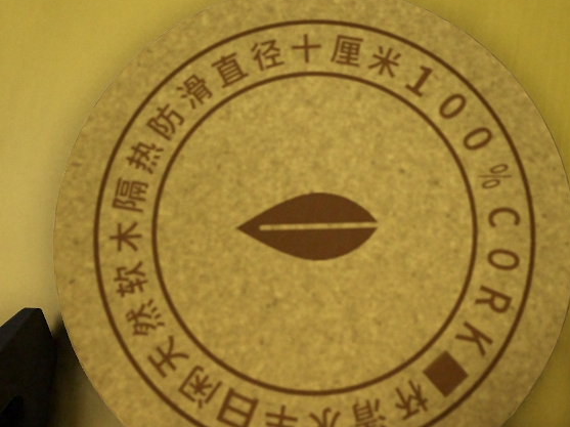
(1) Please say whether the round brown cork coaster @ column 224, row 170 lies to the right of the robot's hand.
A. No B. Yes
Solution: A.
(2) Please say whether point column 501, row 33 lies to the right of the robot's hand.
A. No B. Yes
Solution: B.
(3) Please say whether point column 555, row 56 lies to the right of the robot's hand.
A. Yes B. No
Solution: A.
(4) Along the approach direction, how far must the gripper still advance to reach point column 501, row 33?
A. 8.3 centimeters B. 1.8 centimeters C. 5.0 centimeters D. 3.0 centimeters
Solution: C.
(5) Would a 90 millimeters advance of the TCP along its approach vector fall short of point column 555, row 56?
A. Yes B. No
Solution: B.
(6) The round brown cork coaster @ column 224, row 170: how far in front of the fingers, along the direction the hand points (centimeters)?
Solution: 2.2 centimeters
